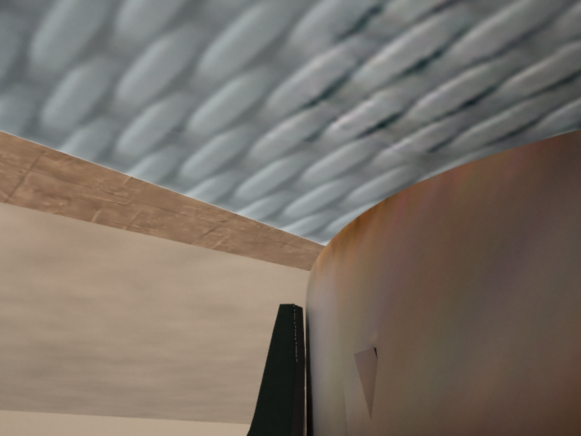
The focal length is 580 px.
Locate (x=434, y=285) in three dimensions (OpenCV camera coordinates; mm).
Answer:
(16, 8, 66)

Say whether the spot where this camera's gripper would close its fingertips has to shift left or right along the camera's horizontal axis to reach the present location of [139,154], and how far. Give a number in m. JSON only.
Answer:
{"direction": "left", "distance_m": 0.041}

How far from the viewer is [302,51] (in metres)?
0.109

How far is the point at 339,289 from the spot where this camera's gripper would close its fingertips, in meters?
0.039

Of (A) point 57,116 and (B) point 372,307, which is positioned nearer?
(B) point 372,307

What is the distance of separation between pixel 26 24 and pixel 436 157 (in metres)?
0.094

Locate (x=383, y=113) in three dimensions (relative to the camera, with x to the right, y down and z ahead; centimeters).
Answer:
(2.0, -2.3, 12.6)

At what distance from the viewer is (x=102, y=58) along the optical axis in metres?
0.108

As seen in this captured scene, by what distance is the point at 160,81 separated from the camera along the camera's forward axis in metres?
0.115

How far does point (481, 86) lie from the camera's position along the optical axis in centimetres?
11.9

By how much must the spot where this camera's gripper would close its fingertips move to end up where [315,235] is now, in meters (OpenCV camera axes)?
(0.002, -0.021, 0.057)

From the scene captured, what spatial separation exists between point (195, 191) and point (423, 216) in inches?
3.63

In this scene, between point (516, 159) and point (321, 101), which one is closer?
point (516, 159)

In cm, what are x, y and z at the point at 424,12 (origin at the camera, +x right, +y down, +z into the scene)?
(2.4, -3.6, 10.1)

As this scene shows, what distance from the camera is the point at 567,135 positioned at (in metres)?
0.062

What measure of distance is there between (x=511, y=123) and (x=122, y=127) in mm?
87

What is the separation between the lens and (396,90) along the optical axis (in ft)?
0.392

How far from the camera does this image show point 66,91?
0.116m

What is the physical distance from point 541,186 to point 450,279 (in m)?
0.014

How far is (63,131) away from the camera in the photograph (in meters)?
0.127

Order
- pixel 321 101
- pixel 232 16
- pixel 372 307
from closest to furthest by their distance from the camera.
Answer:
pixel 372 307 → pixel 232 16 → pixel 321 101

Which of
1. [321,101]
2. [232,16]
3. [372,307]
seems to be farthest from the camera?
[321,101]

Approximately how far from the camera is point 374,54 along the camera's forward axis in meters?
0.110

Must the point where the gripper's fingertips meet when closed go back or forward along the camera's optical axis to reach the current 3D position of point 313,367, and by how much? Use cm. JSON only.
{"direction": "back", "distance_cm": 2.5}

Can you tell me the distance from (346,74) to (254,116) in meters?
0.023

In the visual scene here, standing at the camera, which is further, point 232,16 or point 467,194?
point 232,16
